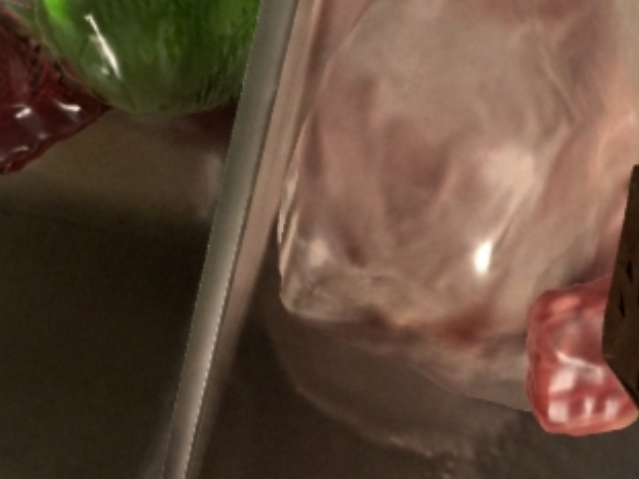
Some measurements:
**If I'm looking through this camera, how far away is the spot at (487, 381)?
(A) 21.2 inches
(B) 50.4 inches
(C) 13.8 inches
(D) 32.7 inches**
C

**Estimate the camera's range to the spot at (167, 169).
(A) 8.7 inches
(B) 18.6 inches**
B

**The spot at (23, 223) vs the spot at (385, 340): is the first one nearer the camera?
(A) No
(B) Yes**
A

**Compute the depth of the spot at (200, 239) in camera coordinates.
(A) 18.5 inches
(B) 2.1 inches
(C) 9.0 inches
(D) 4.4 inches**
A

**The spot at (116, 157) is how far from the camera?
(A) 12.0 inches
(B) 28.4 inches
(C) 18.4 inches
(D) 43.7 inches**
C

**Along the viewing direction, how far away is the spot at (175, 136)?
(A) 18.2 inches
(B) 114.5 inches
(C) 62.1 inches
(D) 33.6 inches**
A

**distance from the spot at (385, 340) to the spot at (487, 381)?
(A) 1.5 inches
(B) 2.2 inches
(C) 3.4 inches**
B

